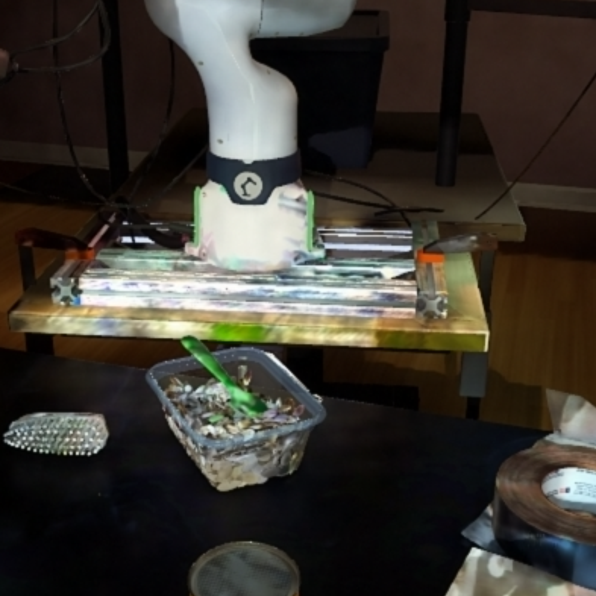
Comparing pixel [207, 272] with the green spoon at [238, 398], the object at greater depth is pixel [207, 272].
Relative to the camera, pixel [73, 463] sits at a depth of 96 cm.
The distance from the camera to pixel [244, 210] is 116 cm.
